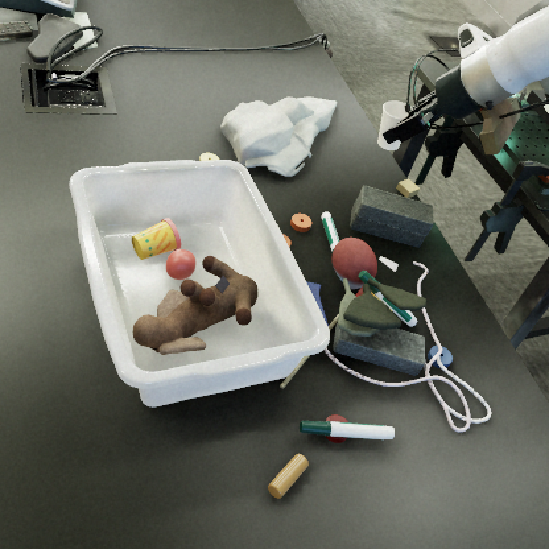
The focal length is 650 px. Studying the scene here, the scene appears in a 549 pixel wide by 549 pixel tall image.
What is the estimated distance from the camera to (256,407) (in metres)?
0.847

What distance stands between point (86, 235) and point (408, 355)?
1.528 feet

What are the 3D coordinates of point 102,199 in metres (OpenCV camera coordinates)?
(-0.250, -0.109, 0.953)

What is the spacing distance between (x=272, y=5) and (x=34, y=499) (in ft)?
4.387

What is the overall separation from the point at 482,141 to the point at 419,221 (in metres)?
0.174

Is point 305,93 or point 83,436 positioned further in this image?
point 305,93

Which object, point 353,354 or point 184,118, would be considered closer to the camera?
point 353,354

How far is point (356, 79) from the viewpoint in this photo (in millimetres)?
2989

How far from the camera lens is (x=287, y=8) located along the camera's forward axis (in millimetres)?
1653

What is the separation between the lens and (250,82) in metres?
1.369

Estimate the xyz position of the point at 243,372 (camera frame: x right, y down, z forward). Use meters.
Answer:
(-0.038, 0.121, 0.814)

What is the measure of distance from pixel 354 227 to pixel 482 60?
34.3 cm

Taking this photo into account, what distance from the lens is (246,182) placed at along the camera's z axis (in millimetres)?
978

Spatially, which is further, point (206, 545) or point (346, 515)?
point (346, 515)

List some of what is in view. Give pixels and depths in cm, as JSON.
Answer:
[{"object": "brown plushie", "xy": [222, 301], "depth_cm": 88.7}, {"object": "grey block", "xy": [388, 210], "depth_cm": 108.3}, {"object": "cloth", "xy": [284, 136], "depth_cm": 116.2}]

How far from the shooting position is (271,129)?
3.751 ft

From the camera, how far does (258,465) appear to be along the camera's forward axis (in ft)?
2.605

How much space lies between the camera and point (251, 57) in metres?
1.441
